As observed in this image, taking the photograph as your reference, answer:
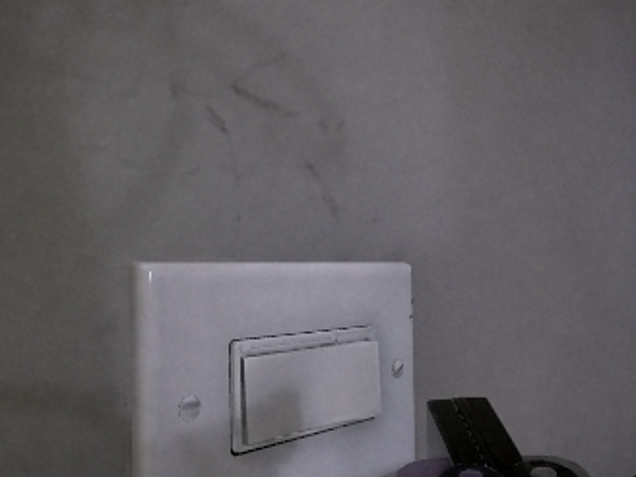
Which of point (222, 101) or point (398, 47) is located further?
point (398, 47)

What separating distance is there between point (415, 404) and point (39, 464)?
0.156 meters

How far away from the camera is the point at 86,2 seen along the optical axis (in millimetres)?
184

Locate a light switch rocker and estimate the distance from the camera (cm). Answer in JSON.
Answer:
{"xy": [297, 384], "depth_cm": 22.0}

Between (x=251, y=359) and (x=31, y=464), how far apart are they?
0.215 feet

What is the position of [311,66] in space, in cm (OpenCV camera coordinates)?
(-0.2, -5.9, 24.6)

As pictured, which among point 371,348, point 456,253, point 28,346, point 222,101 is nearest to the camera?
point 28,346

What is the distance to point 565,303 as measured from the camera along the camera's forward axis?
0.390 m

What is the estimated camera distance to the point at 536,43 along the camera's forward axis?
379mm

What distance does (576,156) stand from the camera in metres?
0.412

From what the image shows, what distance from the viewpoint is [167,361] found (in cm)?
18.7

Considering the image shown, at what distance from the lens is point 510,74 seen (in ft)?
1.167

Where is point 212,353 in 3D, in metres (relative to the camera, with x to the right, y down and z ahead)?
(-0.030, 0.032, 0.198)

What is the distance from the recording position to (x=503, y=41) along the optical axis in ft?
1.153

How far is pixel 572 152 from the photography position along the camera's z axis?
0.408 metres

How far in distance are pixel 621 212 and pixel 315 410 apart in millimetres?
318

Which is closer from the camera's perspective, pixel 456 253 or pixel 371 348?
pixel 371 348

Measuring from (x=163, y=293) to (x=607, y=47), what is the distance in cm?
37.7
